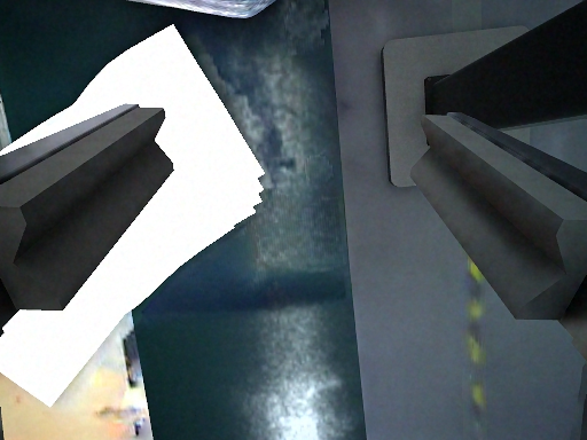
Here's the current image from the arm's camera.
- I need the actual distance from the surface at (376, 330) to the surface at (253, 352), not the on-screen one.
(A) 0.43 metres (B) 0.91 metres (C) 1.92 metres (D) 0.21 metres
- (B) 0.91 metres
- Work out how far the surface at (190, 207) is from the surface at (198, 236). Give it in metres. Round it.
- 0.03 metres.
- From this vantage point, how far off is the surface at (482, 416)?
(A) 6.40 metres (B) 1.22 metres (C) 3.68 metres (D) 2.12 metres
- (B) 1.22 metres
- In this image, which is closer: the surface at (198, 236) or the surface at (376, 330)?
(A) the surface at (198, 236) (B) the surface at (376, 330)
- (A) the surface at (198, 236)
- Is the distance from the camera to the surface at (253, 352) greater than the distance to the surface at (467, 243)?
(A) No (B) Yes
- (B) Yes
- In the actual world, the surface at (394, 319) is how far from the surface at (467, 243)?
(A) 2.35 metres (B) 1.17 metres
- (B) 1.17 metres
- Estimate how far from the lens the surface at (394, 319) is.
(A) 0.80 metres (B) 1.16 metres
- (B) 1.16 metres
